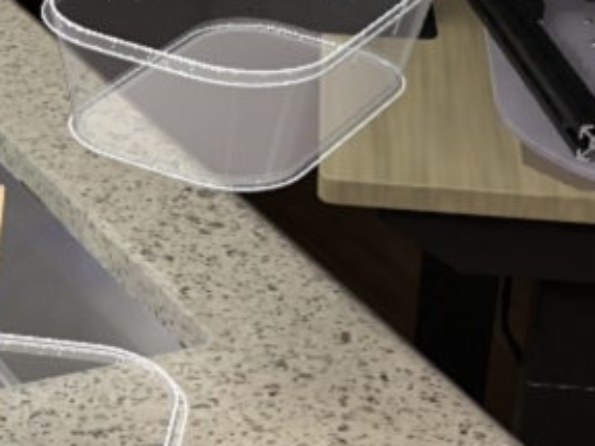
<question>Does the camera see the spot at x=477, y=293 at a greater distance than the clear lunchbox at pixel x=260, y=96?</question>
<answer>yes</answer>
<question>Given 0.81 meters, is the spot at x=229, y=430 nearer the camera than that?</question>
<answer>no</answer>
<question>the camera and the spot at x=15, y=220 less than 2 meters apart?</question>
<answer>yes</answer>
<question>How far is the spot at x=517, y=96 from where the picture was taken? Tell me briefly.</question>
<answer>1.55 meters, roughly.</answer>
<question>Need to know if the spot at x=419, y=220 is further from the camera than the spot at x=581, y=7.</question>
<answer>no</answer>
<question>What's the range from the camera to the spot at x=131, y=179? Tell me briefly.</question>
<answer>I'd estimate 1.31 meters.</answer>
